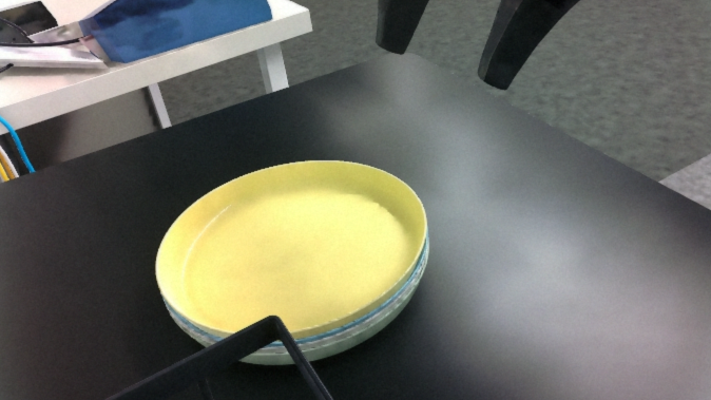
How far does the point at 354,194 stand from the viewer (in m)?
0.486

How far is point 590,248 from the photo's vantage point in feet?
1.413

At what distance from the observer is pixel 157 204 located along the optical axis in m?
0.548

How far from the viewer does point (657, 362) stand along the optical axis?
1.141 feet

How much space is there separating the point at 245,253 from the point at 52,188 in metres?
0.261

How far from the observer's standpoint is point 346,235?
44.5 centimetres

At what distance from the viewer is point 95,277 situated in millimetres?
477

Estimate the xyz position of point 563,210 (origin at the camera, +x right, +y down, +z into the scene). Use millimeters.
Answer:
(157, 8, 468)

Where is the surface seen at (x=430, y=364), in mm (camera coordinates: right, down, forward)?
(45, 97, 368)

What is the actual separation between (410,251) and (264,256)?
4.04 inches

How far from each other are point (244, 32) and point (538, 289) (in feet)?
2.078

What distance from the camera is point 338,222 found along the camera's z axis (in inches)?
18.10

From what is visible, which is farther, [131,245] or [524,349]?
[131,245]

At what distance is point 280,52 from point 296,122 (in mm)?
377

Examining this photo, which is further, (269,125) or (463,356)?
(269,125)

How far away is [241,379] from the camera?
37.8 cm

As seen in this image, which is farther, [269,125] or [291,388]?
[269,125]
